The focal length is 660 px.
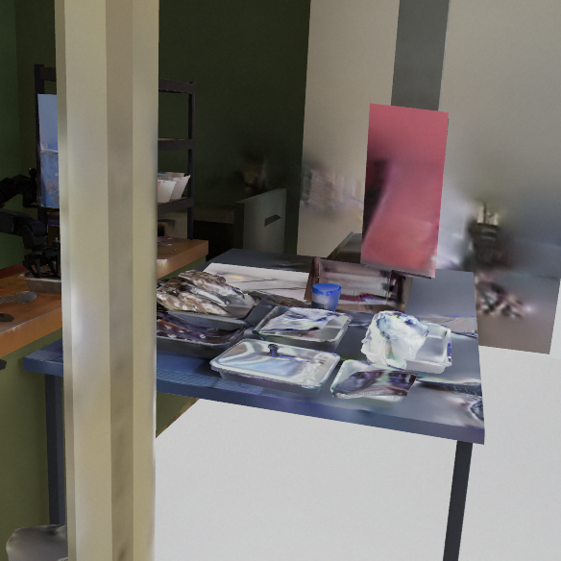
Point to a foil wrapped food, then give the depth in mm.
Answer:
(198, 301), 2384 mm

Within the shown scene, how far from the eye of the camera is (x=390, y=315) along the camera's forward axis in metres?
2.235

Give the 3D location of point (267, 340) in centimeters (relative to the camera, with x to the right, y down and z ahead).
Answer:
(-4.2, 19.3, 211.9)

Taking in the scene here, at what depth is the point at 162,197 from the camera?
10.162 ft

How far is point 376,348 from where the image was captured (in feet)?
6.725

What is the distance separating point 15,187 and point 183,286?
33.14 inches

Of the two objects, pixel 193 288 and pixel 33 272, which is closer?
pixel 33 272

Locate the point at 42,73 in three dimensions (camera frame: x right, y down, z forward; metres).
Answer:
(-0.897, -0.781, 2.458)

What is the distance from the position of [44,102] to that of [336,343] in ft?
4.687

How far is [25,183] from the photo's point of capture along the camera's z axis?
267.1 centimetres

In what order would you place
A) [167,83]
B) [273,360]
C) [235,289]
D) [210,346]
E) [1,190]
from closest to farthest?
[273,360], [210,346], [235,289], [1,190], [167,83]

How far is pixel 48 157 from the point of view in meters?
2.523

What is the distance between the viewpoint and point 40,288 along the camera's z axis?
2279mm

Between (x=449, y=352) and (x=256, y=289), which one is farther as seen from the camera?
(x=256, y=289)

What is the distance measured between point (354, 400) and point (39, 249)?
1261 millimetres

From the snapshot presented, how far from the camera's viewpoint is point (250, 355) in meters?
1.916

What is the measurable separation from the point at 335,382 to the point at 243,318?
23.21 inches

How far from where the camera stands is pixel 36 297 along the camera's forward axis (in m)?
2.179
